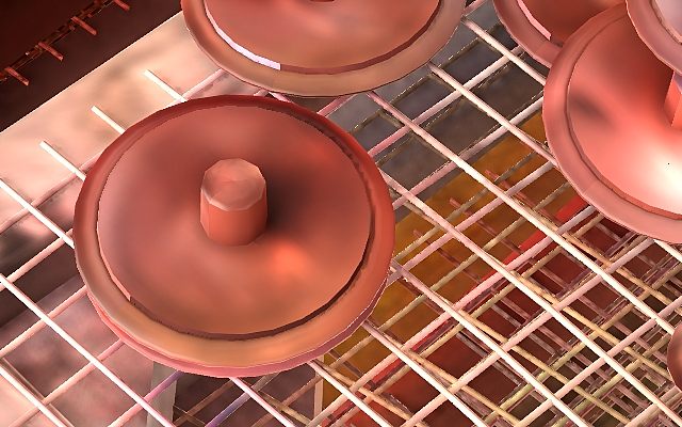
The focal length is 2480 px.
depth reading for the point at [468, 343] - 75.8cm
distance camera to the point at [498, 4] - 61.0cm
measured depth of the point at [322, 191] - 54.6cm
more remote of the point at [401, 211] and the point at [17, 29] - the point at [17, 29]
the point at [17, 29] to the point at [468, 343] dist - 17.3cm
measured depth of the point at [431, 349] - 61.6cm
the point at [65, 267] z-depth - 58.4cm
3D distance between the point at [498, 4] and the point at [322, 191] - 9.0cm
